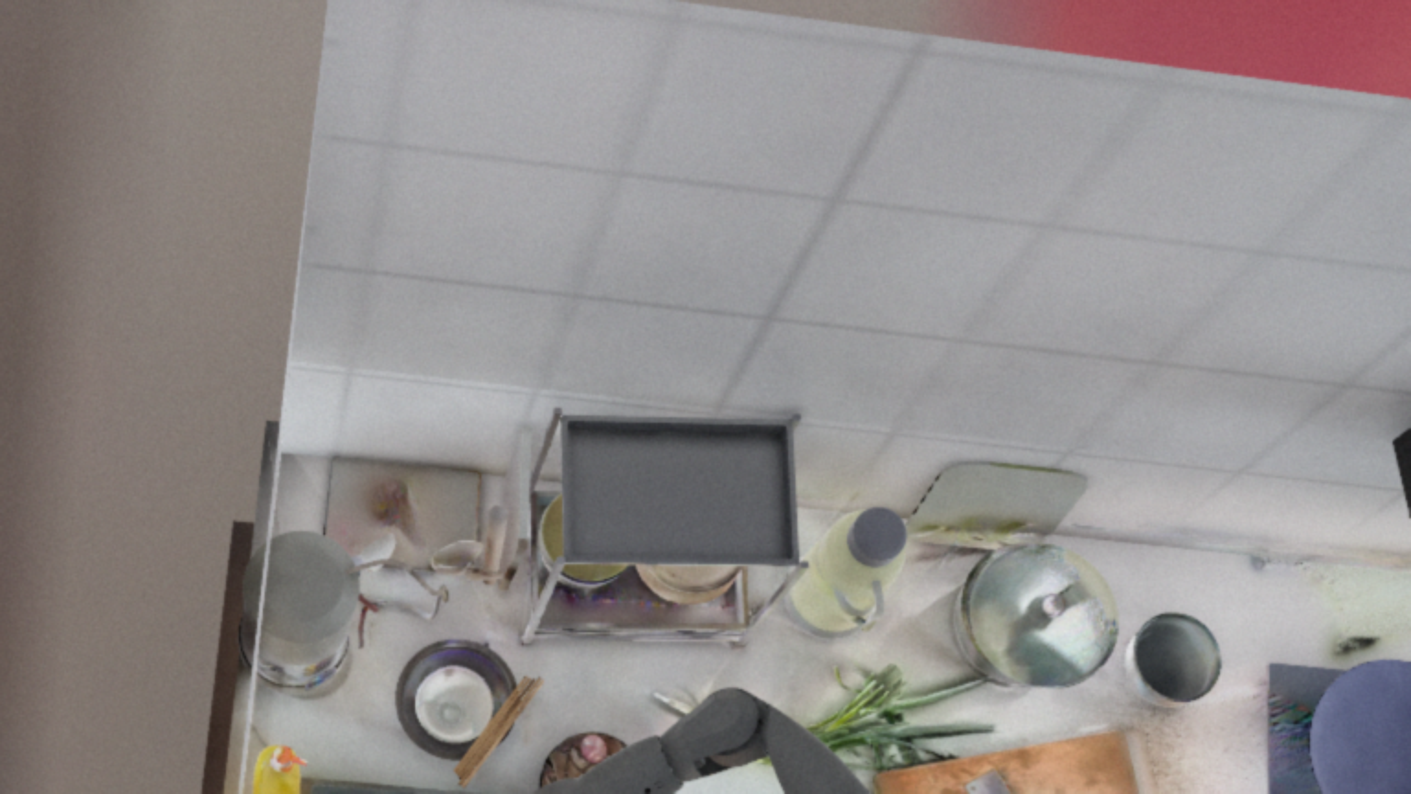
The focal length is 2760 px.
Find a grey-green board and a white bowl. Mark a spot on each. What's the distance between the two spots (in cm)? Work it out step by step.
Grey-green board: pixel (1011, 489), depth ≈ 475.7 cm
White bowl: pixel (463, 714), depth ≈ 472.9 cm
Gap across the image ≈ 101.8 cm
Depth gap = 475.7 - 472.9 = 2.8 cm
Straight-line distance = √(gap across the image² + depth gap²) = √(101.8² + 2.8²) = 101.8 cm
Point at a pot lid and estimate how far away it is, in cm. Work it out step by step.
Pixel: (1068, 611)
Opposite edges: (970, 616), (1118, 616)
Size in the image = 1118 - 970 = 148 px
Physical size ≈ 26.9 cm
Distance = focal length · physical size / size in the image = 2760 · 26.9 / 148 = 501.6 cm
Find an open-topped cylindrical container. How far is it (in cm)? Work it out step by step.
Pixel: (1169, 649)
Opposite edges: (1140, 694), (1207, 627)
Size in the image = √((1207 - 1140)² + (694 - 627)²) = 95 px
Physical size ≈ 17.1 cm
Distance = focal length · physical size / size in the image = 2760 · 17.1 / 95 = 496.8 cm
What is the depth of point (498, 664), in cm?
470.9
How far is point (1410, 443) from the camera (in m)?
4.39
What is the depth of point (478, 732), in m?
4.66
